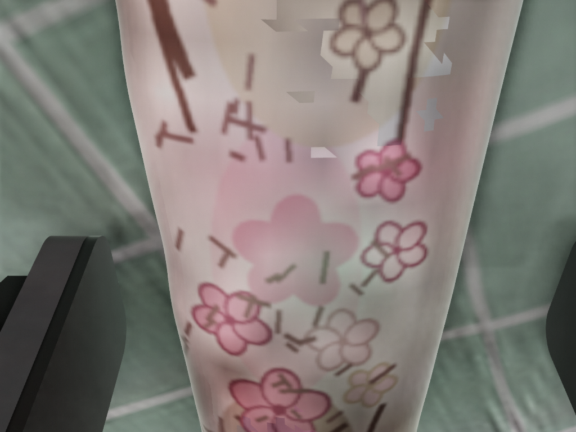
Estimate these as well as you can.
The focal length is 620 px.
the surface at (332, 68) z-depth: 6cm
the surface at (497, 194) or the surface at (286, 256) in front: the surface at (286, 256)
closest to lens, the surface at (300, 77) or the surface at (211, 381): the surface at (300, 77)
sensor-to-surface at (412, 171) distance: 7cm
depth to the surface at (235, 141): 7cm
